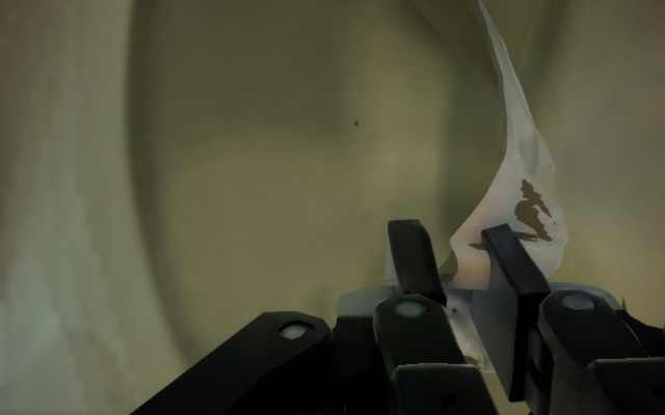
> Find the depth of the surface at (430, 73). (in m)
0.276 m.
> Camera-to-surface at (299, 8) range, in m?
0.259 m.
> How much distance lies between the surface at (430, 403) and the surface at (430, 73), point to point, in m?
0.195 m.
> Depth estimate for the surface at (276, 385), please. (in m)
0.109 m.
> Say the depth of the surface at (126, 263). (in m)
0.241 m.
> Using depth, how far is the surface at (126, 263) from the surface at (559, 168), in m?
0.148 m.
